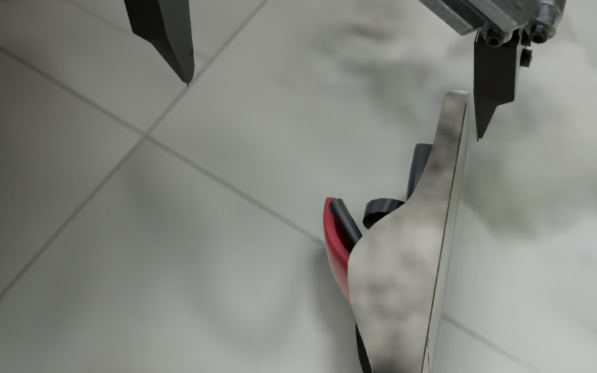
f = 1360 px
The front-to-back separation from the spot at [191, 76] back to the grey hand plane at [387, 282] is 7.8 centimetres.
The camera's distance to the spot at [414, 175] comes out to 60.1 centimetres.
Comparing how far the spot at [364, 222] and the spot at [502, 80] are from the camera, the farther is the spot at [364, 222].
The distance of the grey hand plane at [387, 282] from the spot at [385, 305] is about 1.0 centimetres.
